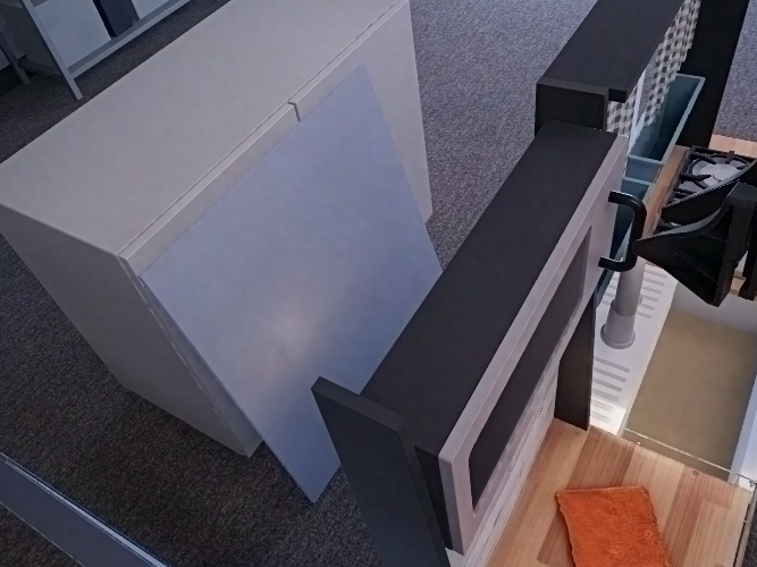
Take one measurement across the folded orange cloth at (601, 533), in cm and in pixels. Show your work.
Real span ≈ 11.2 cm
Opposite edges: (568, 543), (656, 519)
Span in the image = √((656 - 568)² + (543 - 519)²) = 91 px
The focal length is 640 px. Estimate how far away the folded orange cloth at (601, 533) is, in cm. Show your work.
Distance = focal length × real span / span in the image = 640 × 11.2 / 91 = 78.8 cm
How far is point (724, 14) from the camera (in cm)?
104.4
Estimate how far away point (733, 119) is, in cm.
208.8
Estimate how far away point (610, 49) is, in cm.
56.0
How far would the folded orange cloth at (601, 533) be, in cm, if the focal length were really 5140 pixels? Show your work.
Distance = focal length × real span / span in the image = 5140 × 11.2 / 91 = 632.6 cm
